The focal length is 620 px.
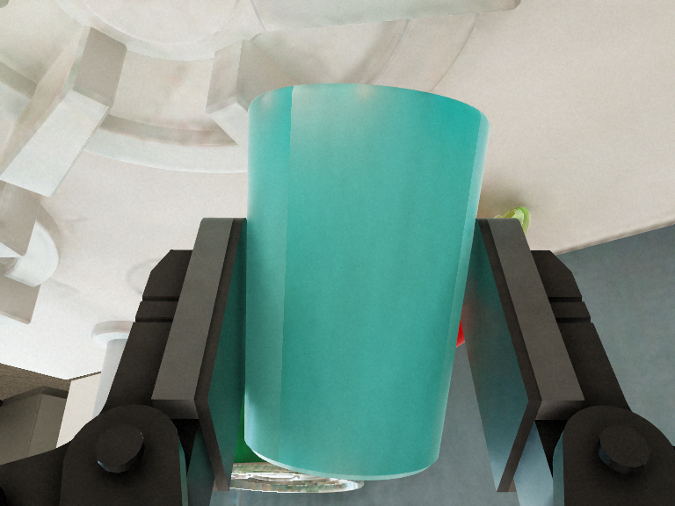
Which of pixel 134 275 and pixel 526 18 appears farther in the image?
pixel 134 275

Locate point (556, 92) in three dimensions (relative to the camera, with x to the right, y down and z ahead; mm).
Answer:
(55, -40, 154)

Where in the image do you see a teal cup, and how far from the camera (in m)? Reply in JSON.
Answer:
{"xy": [338, 242], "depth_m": 0.086}

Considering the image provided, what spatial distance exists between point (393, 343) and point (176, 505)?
1.48 inches

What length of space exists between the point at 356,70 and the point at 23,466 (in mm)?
111

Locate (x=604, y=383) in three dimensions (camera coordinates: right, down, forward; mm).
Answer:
(34, 17, 79)

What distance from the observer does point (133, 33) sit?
13.3 centimetres

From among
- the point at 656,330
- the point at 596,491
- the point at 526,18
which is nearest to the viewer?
the point at 596,491

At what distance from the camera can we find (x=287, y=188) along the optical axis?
8.9 cm

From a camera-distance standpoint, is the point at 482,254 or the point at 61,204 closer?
the point at 482,254

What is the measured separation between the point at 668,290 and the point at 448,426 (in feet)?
0.339

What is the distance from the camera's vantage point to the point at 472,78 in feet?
0.493

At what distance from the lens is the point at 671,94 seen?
153 millimetres

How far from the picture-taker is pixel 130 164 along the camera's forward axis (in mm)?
187

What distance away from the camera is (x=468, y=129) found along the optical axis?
9.1 centimetres

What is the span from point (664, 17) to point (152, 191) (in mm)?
149

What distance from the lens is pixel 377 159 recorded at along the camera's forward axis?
0.280 ft

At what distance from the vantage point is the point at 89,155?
0.183m
